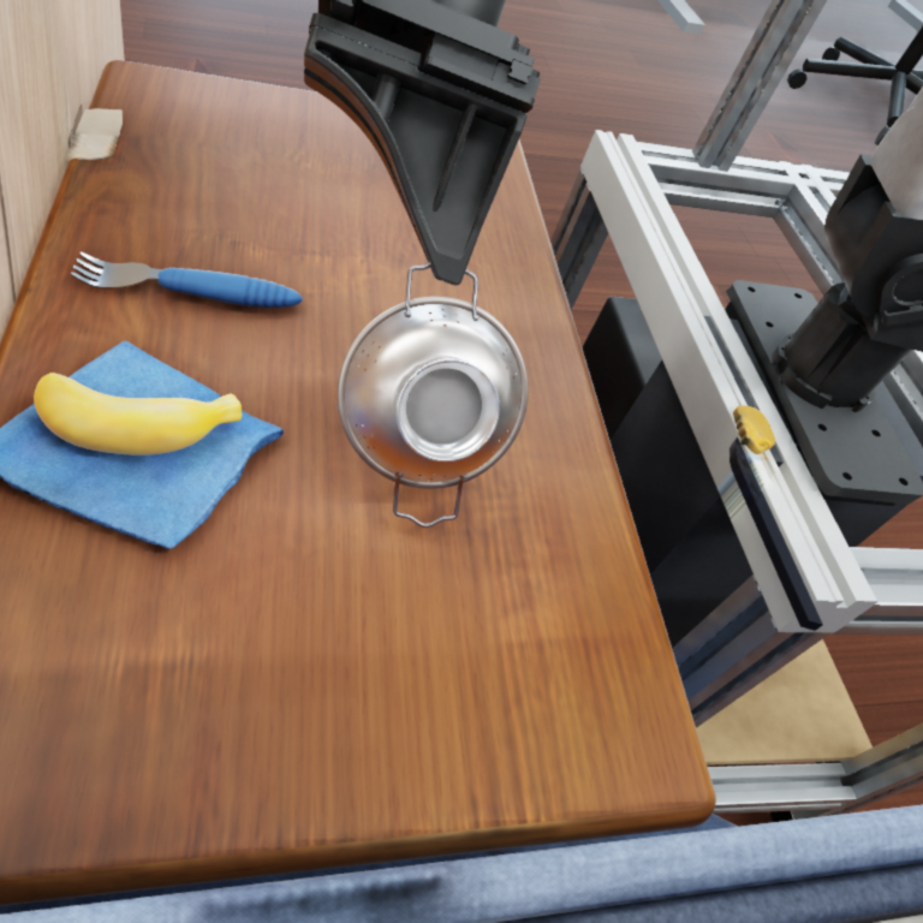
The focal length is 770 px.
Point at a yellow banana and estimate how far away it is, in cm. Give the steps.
Pixel: (153, 432)
Opposite edges: (34, 407), (212, 428)
Size in the image = √((212 - 34)² + (428 - 407)²) = 179 px
Actual size ≈ 8.6 cm
Depth = focal length · actual size / size in the image = 770 · 8.6 / 179 = 37.0 cm
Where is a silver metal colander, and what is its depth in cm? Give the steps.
Pixel: (445, 429)
Opposite edges: (373, 469), (491, 315)
Size in the image = √((491 - 373)² + (469 - 315)²) = 194 px
Actual size ≈ 9.7 cm
Depth = focal length · actual size / size in the image = 770 · 9.7 / 194 = 38.5 cm
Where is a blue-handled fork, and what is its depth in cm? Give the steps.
Pixel: (267, 293)
Opposite edges: (73, 267), (302, 300)
Size in the image = √((302 - 73)² + (300 - 267)²) = 231 px
Actual size ≈ 14.4 cm
Depth = focal length · actual size / size in the image = 770 · 14.4 / 231 = 48.0 cm
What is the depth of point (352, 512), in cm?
41.2
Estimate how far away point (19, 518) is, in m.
0.373
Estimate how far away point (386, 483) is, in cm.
42.9
